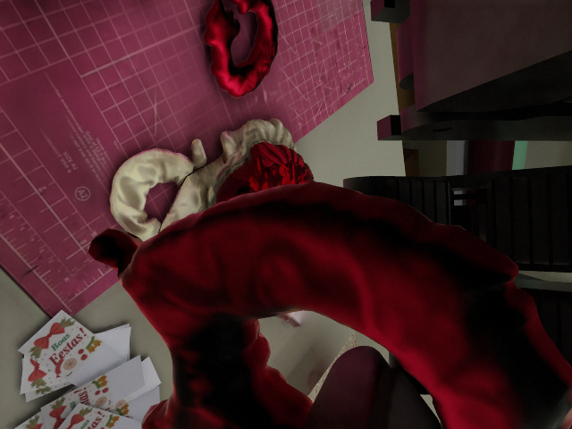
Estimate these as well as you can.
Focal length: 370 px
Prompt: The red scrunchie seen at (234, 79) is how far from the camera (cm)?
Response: about 31.1 centimetres

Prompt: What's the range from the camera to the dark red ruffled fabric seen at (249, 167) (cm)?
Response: about 31.1 centimetres

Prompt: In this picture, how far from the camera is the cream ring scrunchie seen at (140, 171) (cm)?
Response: about 28.1 centimetres

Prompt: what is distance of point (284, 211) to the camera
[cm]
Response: about 6.6 centimetres

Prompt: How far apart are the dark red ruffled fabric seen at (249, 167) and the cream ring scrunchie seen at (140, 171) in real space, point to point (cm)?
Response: about 8.5 centimetres

